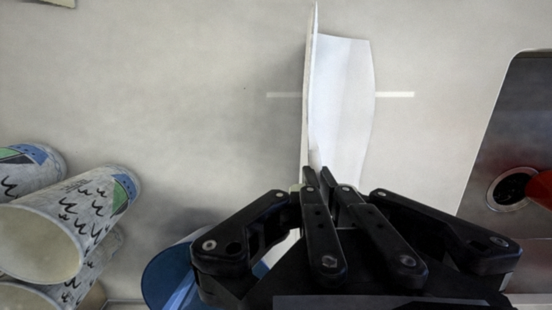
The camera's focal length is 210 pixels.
Compute the distance along the gripper's forward axis from the finger tips to the paper cup near (39,252).
Answer:
Approx. 0.014 metres.
Which way to the paper cup near (39,252) from the tool tip, left or right?
Answer:
Confirmed: left.
